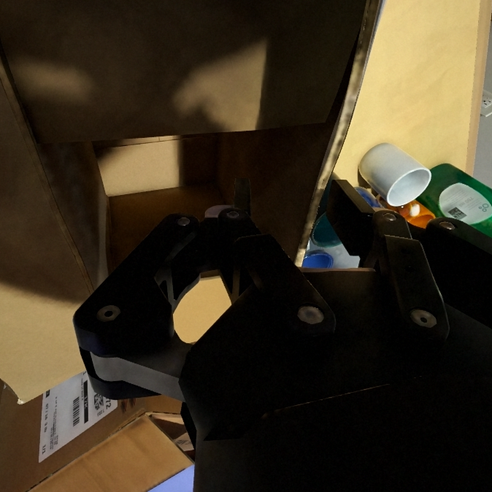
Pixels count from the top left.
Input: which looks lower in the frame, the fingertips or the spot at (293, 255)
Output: the spot at (293, 255)
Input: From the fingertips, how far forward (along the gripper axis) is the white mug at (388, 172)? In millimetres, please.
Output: 335 millimetres
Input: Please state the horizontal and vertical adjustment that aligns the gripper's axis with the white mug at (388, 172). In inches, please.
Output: 8.9 inches to the right / 4.8 inches down
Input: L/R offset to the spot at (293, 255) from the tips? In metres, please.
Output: 0.029 metres to the right
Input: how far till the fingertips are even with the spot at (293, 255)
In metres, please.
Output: 0.085 metres
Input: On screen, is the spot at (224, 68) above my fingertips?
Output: yes
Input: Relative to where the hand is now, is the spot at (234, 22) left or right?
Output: left
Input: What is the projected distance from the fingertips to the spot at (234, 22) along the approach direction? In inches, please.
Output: 0.3 inches
